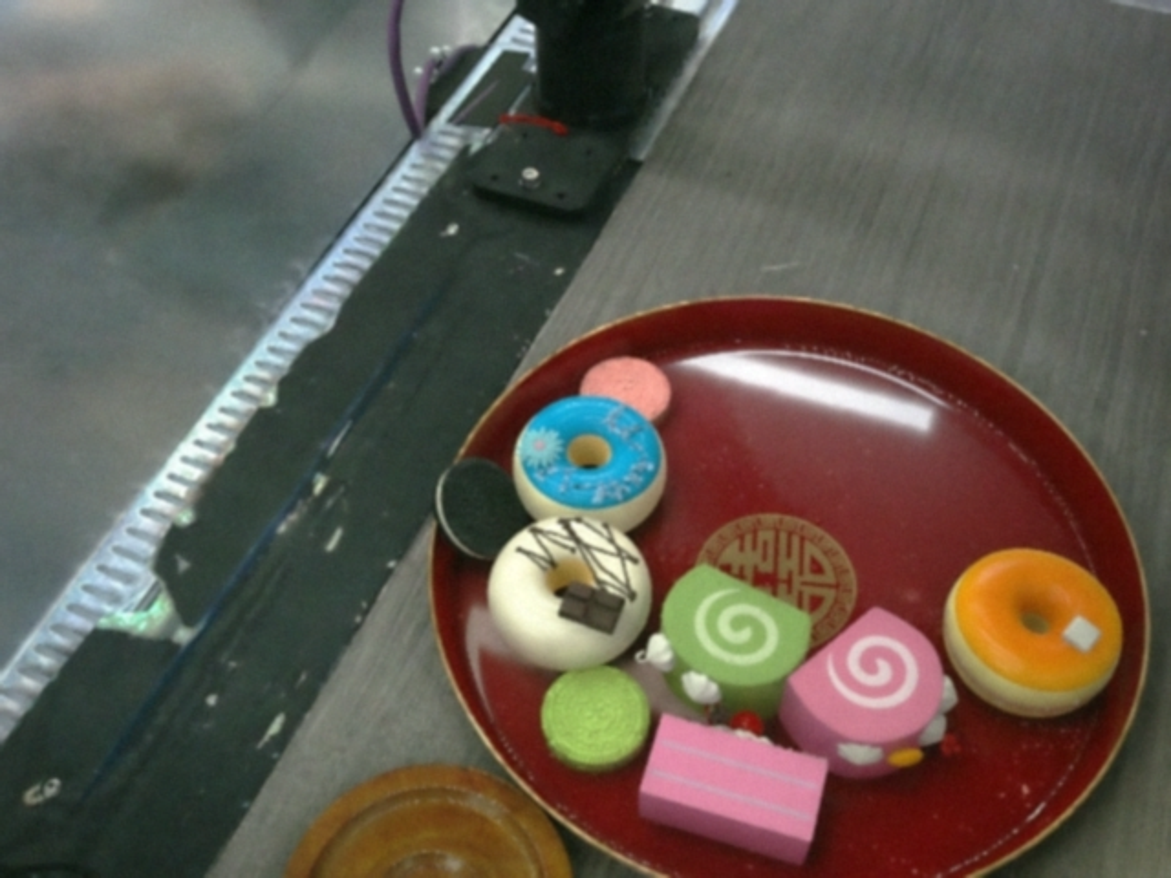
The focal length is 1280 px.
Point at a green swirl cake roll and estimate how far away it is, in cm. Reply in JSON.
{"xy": [719, 642], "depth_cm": 50.6}
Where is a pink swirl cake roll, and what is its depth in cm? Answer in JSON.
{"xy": [849, 699], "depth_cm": 49.1}
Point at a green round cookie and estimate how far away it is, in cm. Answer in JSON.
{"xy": [599, 730], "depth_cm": 51.1}
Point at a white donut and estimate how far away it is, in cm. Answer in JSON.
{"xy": [590, 555], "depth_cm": 53.9}
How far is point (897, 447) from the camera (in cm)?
61.0
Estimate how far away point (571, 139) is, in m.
0.74
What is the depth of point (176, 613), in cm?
55.7
